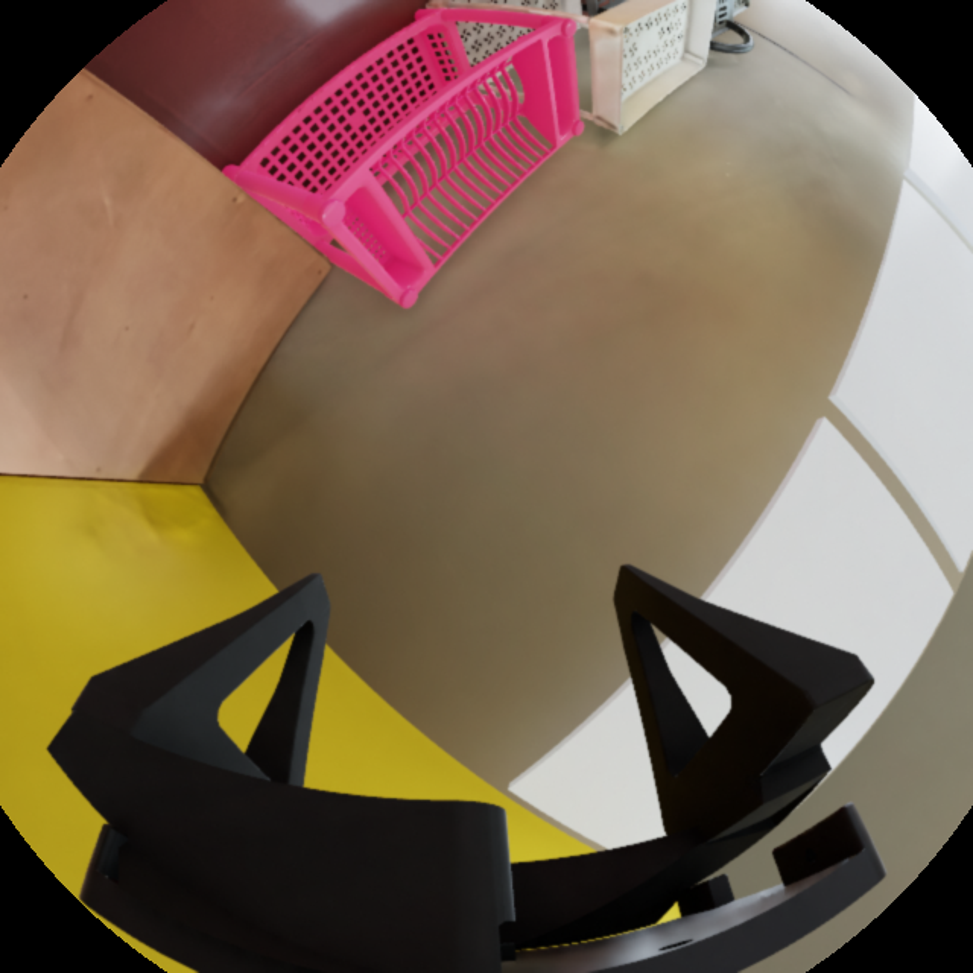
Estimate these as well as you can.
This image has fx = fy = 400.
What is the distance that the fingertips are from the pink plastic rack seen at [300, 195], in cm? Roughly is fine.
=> 41 cm.
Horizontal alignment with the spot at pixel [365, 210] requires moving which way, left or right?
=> Going by the photo, left.
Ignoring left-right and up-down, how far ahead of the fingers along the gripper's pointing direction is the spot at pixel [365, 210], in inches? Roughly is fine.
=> Something like 15 in.
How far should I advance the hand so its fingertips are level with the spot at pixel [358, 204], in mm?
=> 378 mm along the approach axis.
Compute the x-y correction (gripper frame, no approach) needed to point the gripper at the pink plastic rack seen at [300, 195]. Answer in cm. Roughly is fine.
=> It's 17 cm to the left and 21 cm up.
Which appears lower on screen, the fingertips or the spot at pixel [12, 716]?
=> In the photo, the spot at pixel [12, 716] appears lower than the fingertips.
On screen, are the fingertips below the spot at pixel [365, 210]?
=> Yes.
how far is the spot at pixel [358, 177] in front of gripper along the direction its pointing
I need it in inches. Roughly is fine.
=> 12 in in the pointing direction.
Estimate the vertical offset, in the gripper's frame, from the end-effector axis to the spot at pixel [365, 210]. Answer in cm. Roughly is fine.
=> The gripper's vertical error to the spot at pixel [365, 210], expressed in its own frame, is 20 cm up.
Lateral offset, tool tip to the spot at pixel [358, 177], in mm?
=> Estimate: 105 mm to the left.
